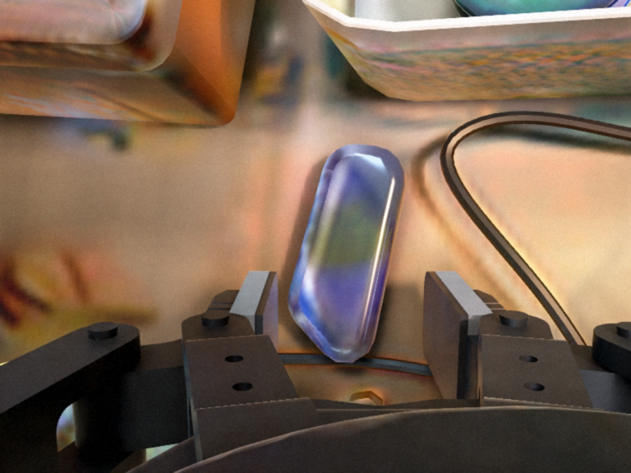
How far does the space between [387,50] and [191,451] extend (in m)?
0.097

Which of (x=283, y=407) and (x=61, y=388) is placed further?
(x=61, y=388)

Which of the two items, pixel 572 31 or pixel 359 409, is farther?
pixel 572 31

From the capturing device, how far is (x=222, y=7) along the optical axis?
0.567ft

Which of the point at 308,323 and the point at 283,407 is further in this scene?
the point at 308,323

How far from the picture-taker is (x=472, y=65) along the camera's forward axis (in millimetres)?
148

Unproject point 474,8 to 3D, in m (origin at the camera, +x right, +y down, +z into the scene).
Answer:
(0.037, -0.053, 0.154)

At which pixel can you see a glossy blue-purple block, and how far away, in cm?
[347, 228], 17.1 cm

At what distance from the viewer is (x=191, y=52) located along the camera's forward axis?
15.8cm

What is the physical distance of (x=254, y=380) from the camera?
0.080 metres

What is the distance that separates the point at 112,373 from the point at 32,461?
0.062 feet

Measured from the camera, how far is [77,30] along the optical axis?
129mm

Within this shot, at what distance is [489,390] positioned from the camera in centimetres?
7.8

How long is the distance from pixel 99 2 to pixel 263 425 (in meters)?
0.100

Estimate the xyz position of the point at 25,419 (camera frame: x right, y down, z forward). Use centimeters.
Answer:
(-3.8, 2.4, 8.7)

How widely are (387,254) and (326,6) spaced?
6.6 centimetres

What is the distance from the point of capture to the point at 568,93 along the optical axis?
0.170 meters

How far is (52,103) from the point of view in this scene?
0.191 m
